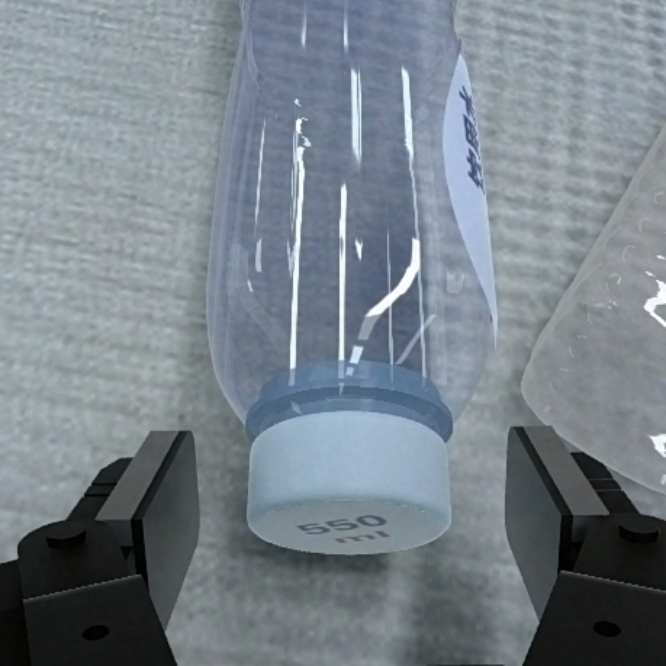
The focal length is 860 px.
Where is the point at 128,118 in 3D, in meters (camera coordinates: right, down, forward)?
(-0.053, -0.056, 0.226)

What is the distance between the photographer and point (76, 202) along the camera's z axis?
21.1cm

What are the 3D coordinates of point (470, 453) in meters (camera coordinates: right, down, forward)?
(0.031, 0.027, 0.193)

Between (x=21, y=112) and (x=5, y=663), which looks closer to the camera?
(x=5, y=663)

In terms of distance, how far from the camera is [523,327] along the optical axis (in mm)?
212

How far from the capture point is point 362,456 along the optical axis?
136mm

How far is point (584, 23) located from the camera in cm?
27.1

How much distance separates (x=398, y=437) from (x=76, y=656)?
0.07 meters

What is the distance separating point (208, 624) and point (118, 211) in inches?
4.01

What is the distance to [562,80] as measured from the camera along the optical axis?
0.26 meters

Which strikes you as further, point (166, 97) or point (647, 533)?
point (166, 97)

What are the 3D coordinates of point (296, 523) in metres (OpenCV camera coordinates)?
(-0.006, 0.032, 0.145)

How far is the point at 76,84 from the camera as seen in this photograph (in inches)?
9.03

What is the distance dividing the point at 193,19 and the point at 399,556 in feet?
0.53

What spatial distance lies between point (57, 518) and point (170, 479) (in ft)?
0.17

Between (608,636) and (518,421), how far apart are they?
12.0cm

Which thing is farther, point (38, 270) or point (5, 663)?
point (38, 270)

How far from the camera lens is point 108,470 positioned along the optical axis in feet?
0.47

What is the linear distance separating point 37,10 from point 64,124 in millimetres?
41

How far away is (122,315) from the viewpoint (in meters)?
0.20

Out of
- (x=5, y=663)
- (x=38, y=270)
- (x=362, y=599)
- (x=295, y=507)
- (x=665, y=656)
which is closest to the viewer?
(x=665, y=656)

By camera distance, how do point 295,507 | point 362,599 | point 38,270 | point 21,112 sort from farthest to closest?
point 21,112 > point 38,270 > point 362,599 > point 295,507

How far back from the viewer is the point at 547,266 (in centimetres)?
22.3
